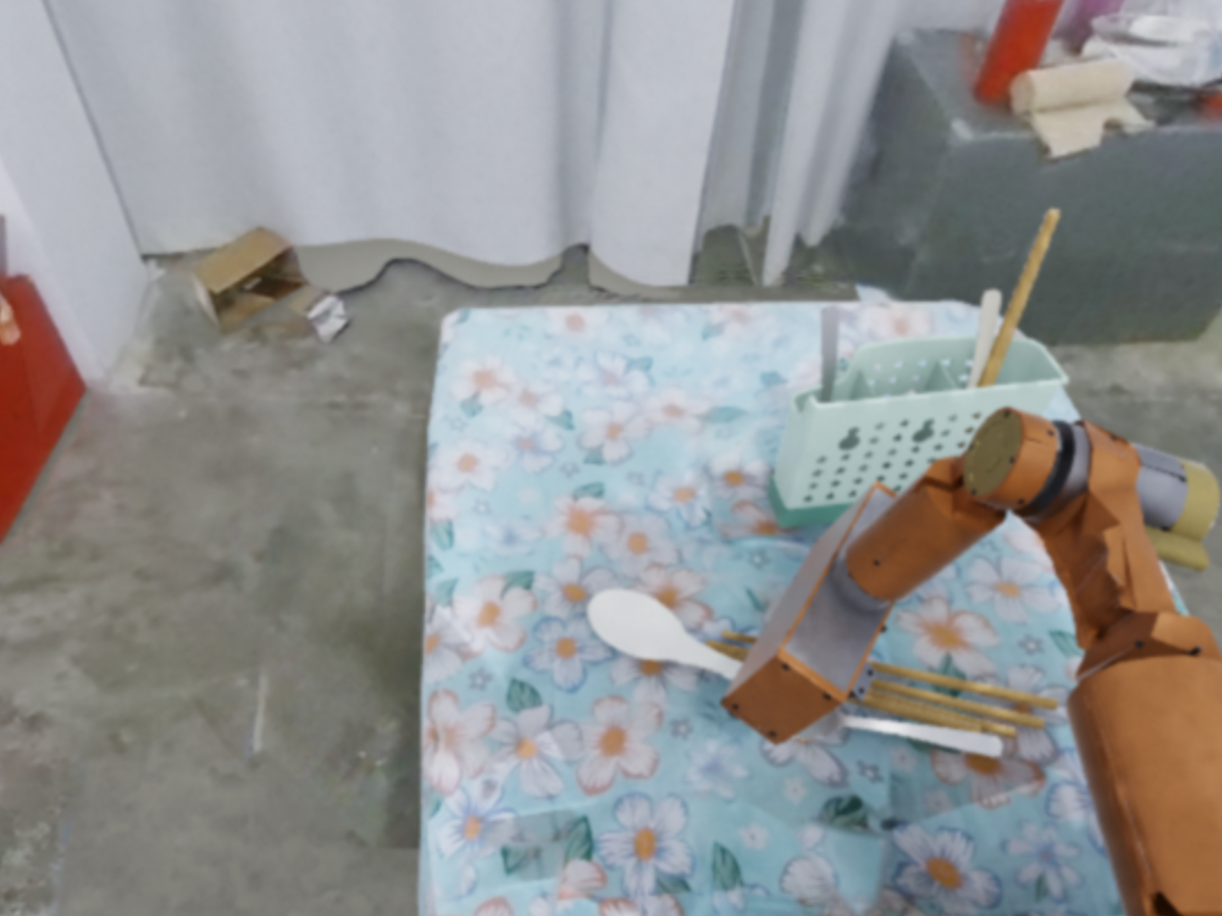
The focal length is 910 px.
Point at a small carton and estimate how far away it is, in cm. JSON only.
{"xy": [273, 266], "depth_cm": 176.4}
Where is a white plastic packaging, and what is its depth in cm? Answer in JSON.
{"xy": [1153, 50], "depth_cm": 140.4}
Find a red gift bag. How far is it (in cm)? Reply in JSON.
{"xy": [3, 358], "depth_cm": 143.6}
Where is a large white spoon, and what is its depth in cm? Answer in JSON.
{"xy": [658, 635], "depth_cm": 71.2}
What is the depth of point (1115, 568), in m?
0.371
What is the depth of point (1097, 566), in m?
0.382
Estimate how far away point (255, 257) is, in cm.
174.0
